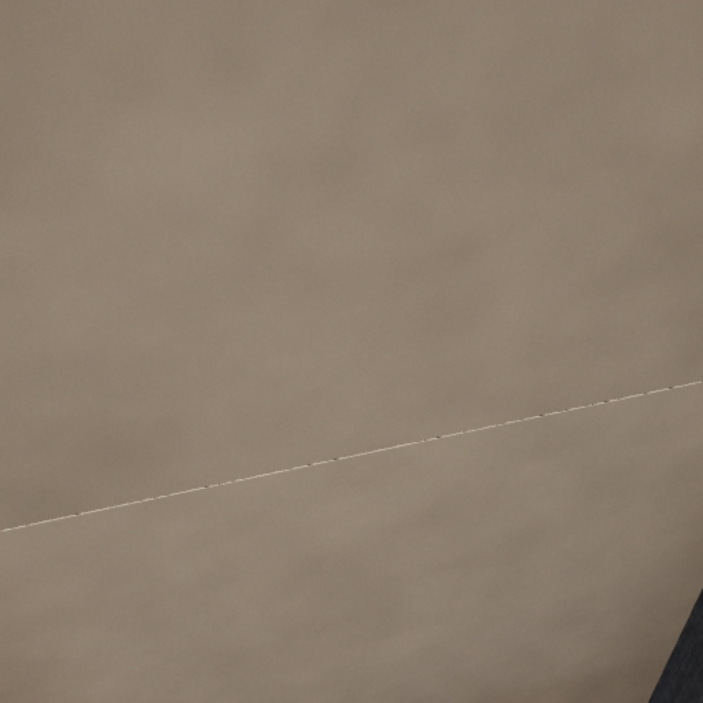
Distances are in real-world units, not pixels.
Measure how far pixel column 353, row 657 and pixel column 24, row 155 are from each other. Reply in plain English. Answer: I get 297 mm.
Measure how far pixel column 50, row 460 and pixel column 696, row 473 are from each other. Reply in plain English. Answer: I get 258 mm.
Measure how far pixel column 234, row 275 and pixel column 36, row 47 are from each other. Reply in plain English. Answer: I get 85 mm.
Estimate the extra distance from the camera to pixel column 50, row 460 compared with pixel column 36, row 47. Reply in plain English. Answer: Roughly 97 mm farther from the camera.
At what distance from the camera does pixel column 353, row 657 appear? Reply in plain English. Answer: It's about 480 mm away.
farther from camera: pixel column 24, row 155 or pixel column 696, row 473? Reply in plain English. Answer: Pixel column 696, row 473, it's more distant.
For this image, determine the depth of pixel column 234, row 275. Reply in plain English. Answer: Somewhere near 300 mm.
